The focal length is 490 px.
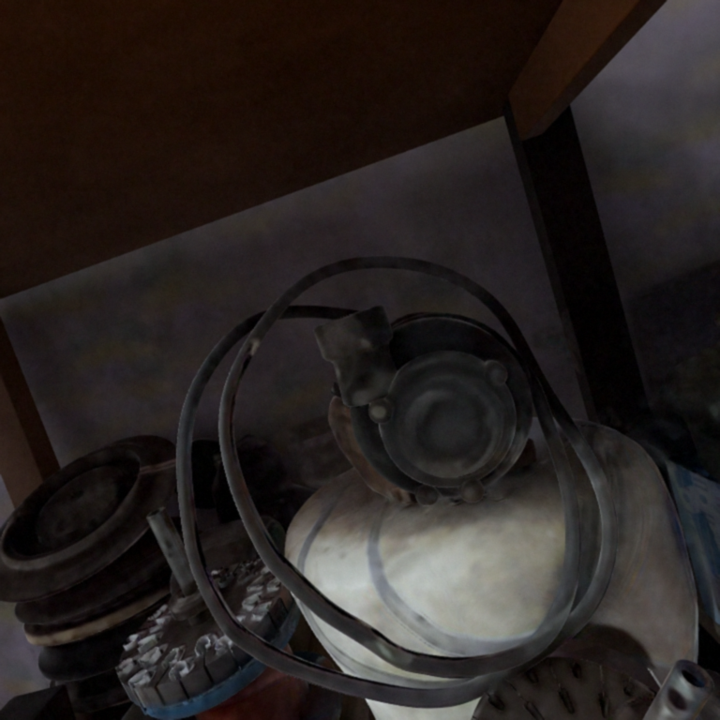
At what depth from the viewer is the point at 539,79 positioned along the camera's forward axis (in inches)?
17.78

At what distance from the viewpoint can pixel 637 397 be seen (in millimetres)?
580

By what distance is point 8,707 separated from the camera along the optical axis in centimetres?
50.4

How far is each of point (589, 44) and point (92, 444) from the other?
0.800 m

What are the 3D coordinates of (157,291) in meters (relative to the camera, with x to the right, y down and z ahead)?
(-0.297, -0.101, 0.723)

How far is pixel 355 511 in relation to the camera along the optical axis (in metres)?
0.467

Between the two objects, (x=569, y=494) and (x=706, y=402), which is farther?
(x=706, y=402)

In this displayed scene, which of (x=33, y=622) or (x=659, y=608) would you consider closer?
(x=659, y=608)

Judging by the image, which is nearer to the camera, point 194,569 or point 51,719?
point 194,569

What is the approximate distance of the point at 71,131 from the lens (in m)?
0.336

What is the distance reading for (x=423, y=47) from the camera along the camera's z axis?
374mm

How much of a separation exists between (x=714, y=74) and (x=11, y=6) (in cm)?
72.8

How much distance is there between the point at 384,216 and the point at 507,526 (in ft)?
1.478

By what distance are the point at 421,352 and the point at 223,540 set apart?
0.357m

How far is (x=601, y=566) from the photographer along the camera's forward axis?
0.316 m

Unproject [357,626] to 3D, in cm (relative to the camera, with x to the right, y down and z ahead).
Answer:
(-0.1, 15.0, 27.8)

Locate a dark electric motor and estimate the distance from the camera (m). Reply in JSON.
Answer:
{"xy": [433, 427], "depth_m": 0.334}

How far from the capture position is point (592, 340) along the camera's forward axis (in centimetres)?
57.5
